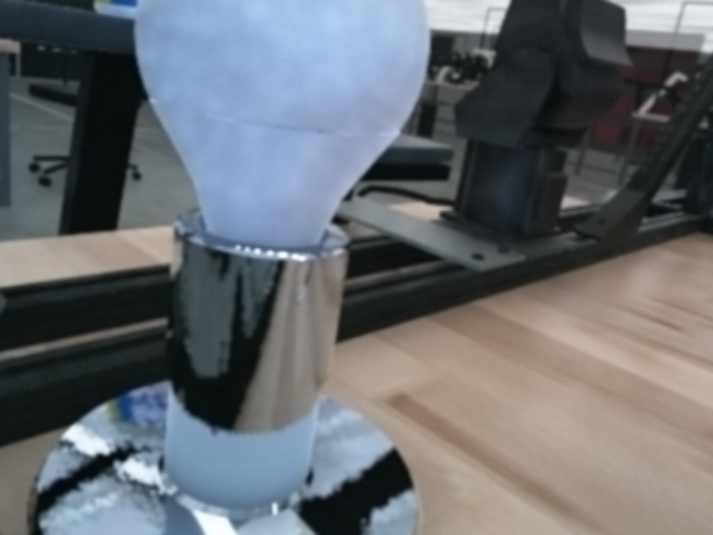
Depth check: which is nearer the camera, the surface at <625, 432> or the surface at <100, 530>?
the surface at <100, 530>
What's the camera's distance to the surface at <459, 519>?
188 mm
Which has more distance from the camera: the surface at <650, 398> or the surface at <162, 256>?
the surface at <162, 256>
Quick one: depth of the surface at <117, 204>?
1106 mm
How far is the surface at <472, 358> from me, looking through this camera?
296 mm
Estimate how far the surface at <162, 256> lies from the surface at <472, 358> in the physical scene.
189 mm
